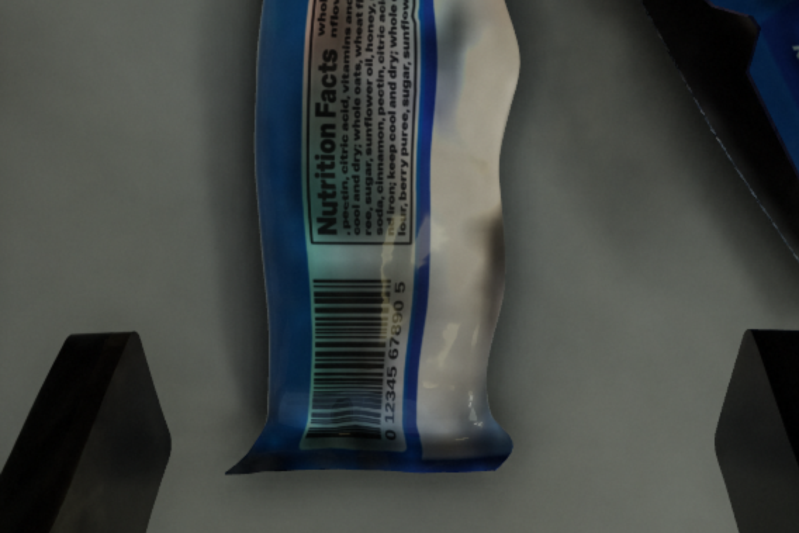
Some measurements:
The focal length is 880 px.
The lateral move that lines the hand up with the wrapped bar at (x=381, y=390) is 1.1 centimeters left.
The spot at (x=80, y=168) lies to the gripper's left.
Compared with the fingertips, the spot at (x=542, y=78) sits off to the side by 2.1 centimeters right.
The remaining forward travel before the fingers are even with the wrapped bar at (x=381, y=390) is 3.1 centimeters.
